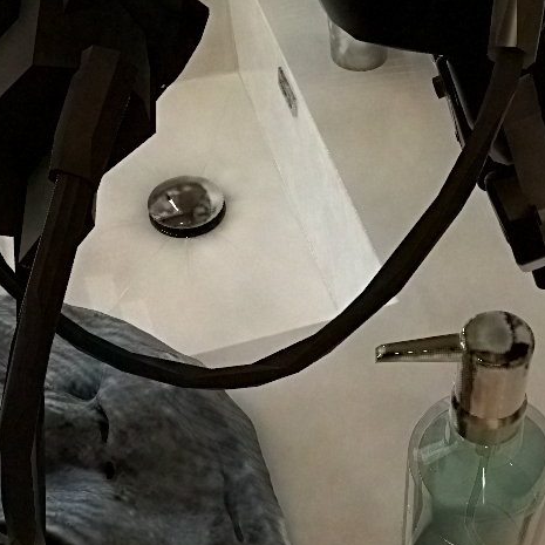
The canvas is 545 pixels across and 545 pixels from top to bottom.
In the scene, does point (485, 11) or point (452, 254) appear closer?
point (485, 11)

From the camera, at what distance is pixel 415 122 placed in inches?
28.46

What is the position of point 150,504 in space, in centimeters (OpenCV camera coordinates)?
(-6.2, 11.8, 45.2)

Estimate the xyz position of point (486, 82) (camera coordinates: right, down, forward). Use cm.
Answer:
(4.9, -4.3, 20.6)

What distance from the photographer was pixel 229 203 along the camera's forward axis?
86.7 centimetres

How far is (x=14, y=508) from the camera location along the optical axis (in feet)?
0.45

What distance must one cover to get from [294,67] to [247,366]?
0.64 m

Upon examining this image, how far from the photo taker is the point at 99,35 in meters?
0.15

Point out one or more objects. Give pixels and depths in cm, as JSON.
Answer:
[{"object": "pump bottle", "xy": [492, 542], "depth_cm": 37.2}]

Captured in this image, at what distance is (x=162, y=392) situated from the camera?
1.524 ft

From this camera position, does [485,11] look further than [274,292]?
No

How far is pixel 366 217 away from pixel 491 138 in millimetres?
516

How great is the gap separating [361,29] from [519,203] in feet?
0.17

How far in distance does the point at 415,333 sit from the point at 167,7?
43.0cm

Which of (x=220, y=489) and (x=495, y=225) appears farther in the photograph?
(x=495, y=225)

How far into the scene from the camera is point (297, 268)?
79.7 centimetres

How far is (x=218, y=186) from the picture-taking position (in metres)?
0.86

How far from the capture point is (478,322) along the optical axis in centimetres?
32.8
